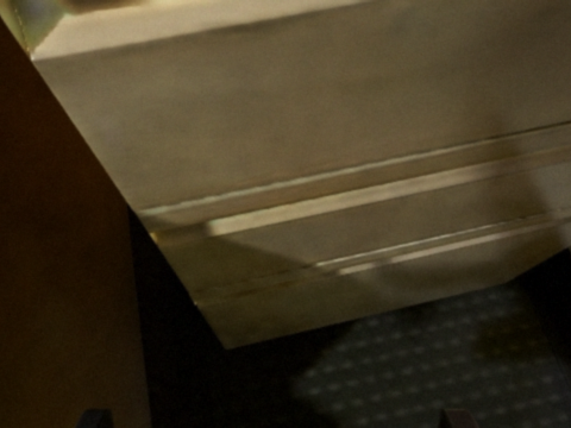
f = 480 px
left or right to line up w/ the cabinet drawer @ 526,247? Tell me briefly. The cabinet drawer @ 526,247 lies to the gripper's right.
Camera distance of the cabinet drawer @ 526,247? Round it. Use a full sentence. The distance between the lens and the cabinet drawer @ 526,247 is 18 inches.
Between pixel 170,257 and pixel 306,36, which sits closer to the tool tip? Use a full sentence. Between pixel 170,257 and pixel 306,36, my fingertips are closest to pixel 306,36.
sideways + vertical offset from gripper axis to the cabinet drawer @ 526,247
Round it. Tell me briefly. Move 10 inches to the right and 3 inches down.
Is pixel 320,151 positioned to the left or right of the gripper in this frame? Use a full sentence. From the hand's current position, pixel 320,151 is to the right.
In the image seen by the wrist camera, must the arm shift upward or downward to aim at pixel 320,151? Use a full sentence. The gripper, to aim squarely at pixel 320,151, must move in the image up.
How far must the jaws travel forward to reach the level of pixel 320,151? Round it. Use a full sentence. Along the gripper's pointing direction, pixel 320,151 lies ahead of the fingertips by 3 inches.
